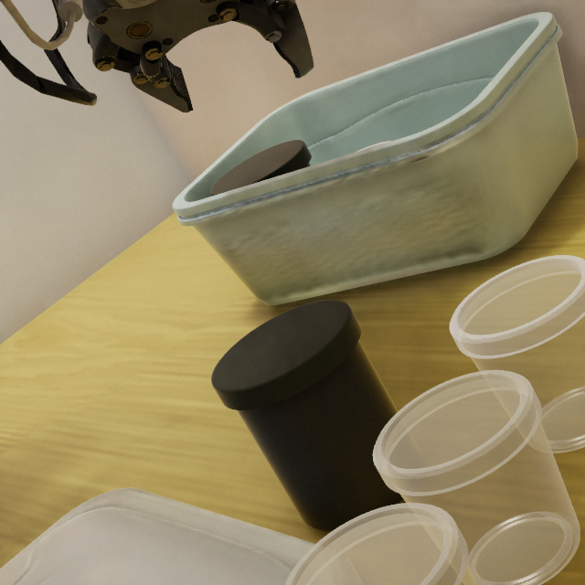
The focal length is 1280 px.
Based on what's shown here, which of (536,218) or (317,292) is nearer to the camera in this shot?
(536,218)

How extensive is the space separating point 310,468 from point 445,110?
0.349 metres

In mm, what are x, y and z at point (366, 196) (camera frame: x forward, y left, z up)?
(666, -39, 50)

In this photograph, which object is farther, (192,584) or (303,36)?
(303,36)

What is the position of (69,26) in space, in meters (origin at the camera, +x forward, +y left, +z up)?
(0.458, 0.080, 0.095)

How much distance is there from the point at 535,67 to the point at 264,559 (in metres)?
0.315

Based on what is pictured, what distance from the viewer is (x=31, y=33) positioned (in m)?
0.425

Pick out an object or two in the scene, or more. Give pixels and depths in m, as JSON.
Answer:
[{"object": "light blue storage bin", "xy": [483, 148], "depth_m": 0.634}]

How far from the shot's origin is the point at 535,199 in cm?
67.6

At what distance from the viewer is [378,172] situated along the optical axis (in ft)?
2.117

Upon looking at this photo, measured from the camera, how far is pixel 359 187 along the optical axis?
2.178ft

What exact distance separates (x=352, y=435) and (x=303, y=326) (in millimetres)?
48

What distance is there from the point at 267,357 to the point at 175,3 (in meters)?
0.204

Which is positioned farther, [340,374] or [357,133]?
[357,133]

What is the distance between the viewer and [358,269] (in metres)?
0.708

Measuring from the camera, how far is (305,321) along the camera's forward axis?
0.511 meters

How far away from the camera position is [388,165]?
2.100 ft

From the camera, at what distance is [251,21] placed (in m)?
0.629
